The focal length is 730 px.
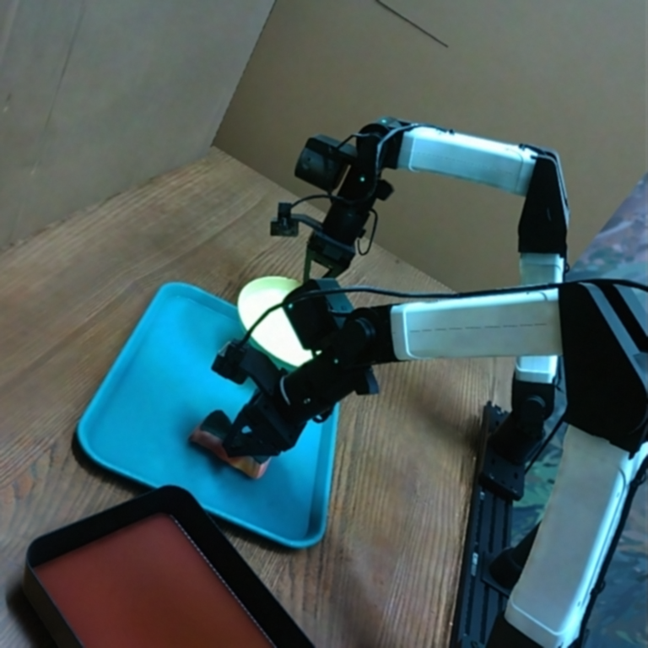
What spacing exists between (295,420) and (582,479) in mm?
326

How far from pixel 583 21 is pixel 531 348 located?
3.277ft

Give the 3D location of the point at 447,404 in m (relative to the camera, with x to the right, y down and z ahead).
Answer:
(0.209, 0.137, 1.240)

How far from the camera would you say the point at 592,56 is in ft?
4.566

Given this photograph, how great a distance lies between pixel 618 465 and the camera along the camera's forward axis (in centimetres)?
57.5

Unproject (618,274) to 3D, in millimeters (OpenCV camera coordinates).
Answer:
(631, -106, 1570)

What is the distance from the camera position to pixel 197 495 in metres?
0.813

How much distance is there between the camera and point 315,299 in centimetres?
80.5

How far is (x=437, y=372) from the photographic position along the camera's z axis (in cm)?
131.3

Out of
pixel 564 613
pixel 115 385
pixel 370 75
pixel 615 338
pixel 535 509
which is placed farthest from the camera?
pixel 535 509

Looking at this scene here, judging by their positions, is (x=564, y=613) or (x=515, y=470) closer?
(x=564, y=613)

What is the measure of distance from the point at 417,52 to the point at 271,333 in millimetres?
755

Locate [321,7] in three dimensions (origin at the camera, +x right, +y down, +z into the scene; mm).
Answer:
(-6, -638, 1474)

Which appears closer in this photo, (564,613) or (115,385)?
(564,613)

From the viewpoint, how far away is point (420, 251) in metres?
1.632

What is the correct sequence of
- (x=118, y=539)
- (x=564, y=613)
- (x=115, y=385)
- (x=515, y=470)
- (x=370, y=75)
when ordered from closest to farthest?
(x=564, y=613), (x=118, y=539), (x=115, y=385), (x=515, y=470), (x=370, y=75)

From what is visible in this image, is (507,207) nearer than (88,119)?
No

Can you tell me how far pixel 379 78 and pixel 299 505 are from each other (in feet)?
3.170

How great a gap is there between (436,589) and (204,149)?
40.67 inches

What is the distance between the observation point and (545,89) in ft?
4.710

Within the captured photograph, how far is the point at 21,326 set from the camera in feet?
2.942

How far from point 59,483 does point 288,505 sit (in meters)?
0.265

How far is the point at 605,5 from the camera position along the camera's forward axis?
1353 millimetres
